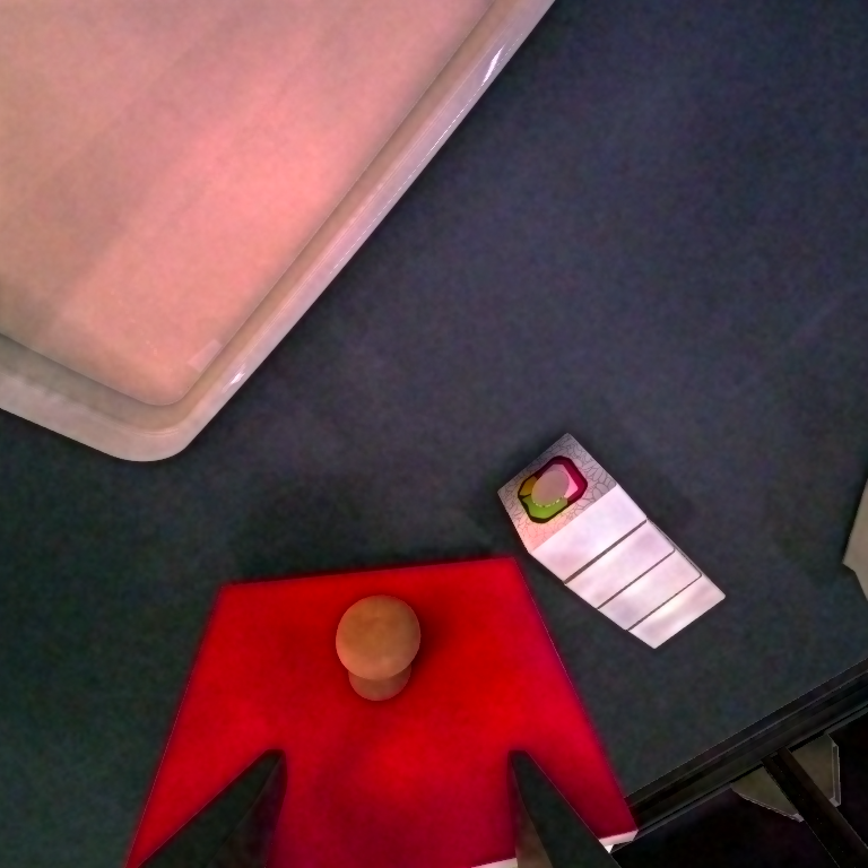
fingertip-to-white block near 597,588 displacement: 0.07 m to the right, 0.00 m up and 0.06 m forward
lateral gap from the fingertips to the white small box near 562,501: 0.05 m to the right
approach-axis distance from the gripper tips to the white small box near 562,501: 0.06 m
finger alignment to the spot at 304,123: 0.03 m to the left and 0.15 m up
jaw tips to the spot at 304,123 forward along the gripper's pointing direction: 0.05 m
